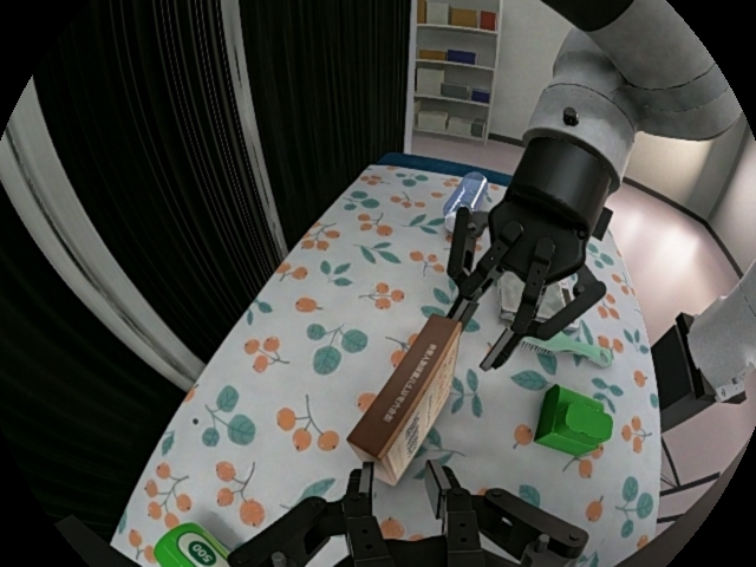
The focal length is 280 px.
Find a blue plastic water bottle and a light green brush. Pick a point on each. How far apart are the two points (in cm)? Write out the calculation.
Blue plastic water bottle: at (473, 187), depth ≈ 46.3 cm
Light green brush: at (558, 340), depth ≈ 28.3 cm
Offset in the image plane ≈ 24.7 cm
Depth offset = 46.3 - 28.3 = 18.0 cm
Distance = √(offset in the image plane² + depth offset²) = √(24.7² + 18.0²) = 30.6 cm
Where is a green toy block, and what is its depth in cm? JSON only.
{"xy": [585, 431], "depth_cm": 17.2}
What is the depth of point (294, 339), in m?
0.318
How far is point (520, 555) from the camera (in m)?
0.067
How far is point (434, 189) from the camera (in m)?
0.560
